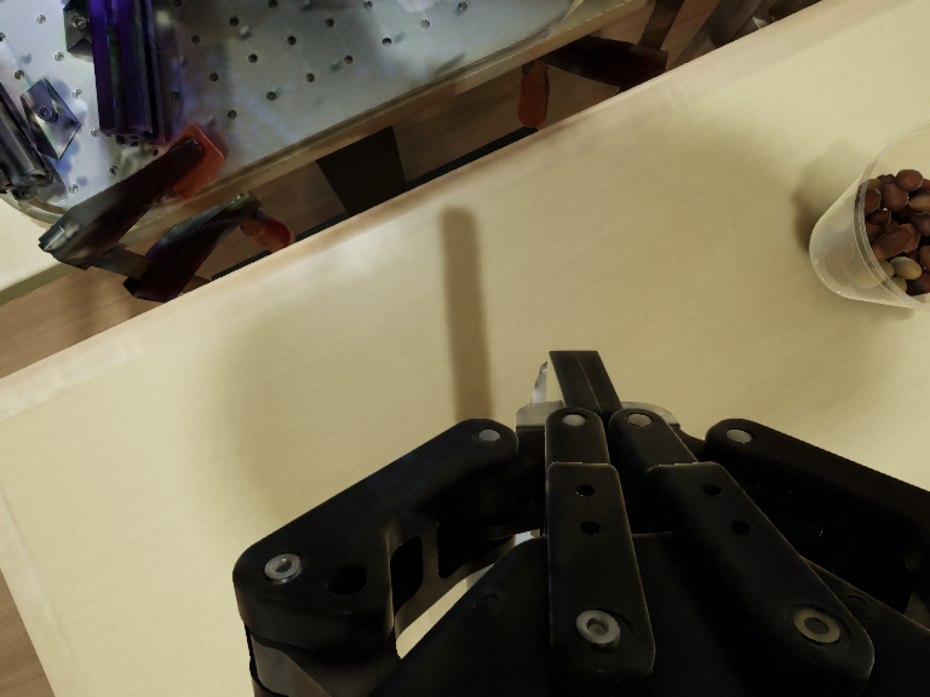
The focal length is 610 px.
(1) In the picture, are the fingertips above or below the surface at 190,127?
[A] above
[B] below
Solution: [B] below
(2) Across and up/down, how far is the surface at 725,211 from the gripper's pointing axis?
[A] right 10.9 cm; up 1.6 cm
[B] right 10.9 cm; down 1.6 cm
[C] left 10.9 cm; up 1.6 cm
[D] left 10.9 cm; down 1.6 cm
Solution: [A] right 10.9 cm; up 1.6 cm
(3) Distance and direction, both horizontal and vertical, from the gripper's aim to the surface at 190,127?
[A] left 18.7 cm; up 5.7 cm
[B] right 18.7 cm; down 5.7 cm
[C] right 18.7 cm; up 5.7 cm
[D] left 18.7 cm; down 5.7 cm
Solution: [A] left 18.7 cm; up 5.7 cm
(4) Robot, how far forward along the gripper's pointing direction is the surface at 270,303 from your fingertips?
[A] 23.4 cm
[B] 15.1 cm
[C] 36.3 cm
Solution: [B] 15.1 cm
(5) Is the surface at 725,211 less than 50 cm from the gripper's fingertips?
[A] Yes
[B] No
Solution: [A] Yes
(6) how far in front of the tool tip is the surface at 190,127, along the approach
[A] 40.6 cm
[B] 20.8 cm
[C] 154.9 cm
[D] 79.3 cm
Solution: [B] 20.8 cm
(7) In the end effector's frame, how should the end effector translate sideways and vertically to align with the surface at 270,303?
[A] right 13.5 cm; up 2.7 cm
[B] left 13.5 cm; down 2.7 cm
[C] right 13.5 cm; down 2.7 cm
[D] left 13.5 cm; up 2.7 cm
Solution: [B] left 13.5 cm; down 2.7 cm
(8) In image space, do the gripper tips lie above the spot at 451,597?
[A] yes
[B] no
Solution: [A] yes
